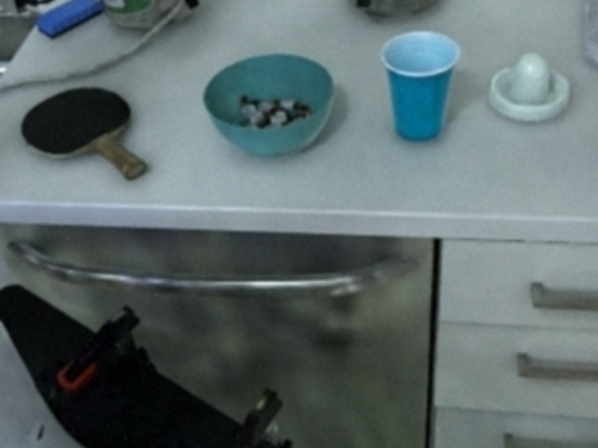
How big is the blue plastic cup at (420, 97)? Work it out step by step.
Physical span: about 13.8 cm
Edges: (420, 32), (420, 142)
Apparent span = 142 - 32 = 110 px
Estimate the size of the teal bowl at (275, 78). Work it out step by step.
Physical span: about 16.8 cm
Edges: (205, 106), (330, 106)
Apparent span = 330 - 205 = 125 px
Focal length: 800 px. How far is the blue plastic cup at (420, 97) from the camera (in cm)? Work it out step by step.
Depth = focal length * physical span / apparent span = 800 * 13.8 / 110 = 100.4 cm
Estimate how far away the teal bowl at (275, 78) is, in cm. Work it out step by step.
Depth = focal length * physical span / apparent span = 800 * 16.8 / 125 = 107.5 cm
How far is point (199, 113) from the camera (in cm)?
114.2
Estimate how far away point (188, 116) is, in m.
1.140
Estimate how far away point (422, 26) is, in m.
1.232
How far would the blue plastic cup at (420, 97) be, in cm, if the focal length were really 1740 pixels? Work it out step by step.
Depth = focal length * physical span / apparent span = 1740 * 13.8 / 110 = 218.3 cm
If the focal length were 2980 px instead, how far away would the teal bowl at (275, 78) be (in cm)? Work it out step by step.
Depth = focal length * physical span / apparent span = 2980 * 16.8 / 125 = 400.5 cm
